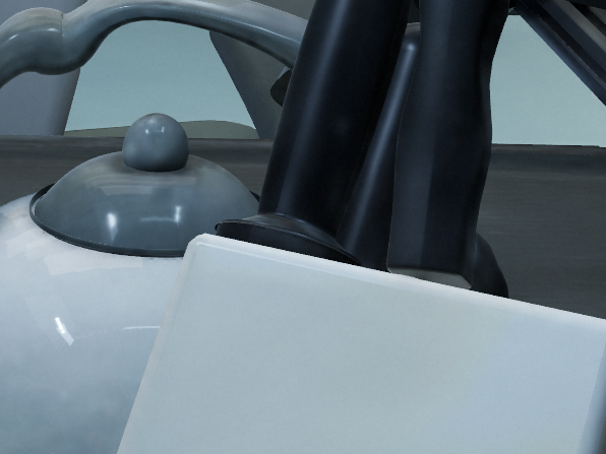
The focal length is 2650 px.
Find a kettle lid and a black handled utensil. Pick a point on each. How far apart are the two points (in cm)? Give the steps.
Kettle lid: pixel (165, 192), depth ≈ 59.7 cm
Black handled utensil: pixel (434, 143), depth ≈ 40.4 cm
Offset in the image plane ≈ 6.5 cm
Depth offset = 59.7 - 40.4 = 19.3 cm
Straight-line distance = √(offset in the image plane² + depth offset²) = √(6.5² + 19.3²) = 20.4 cm
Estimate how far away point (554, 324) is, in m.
0.384
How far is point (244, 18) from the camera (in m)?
0.595
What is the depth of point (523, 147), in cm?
94.4
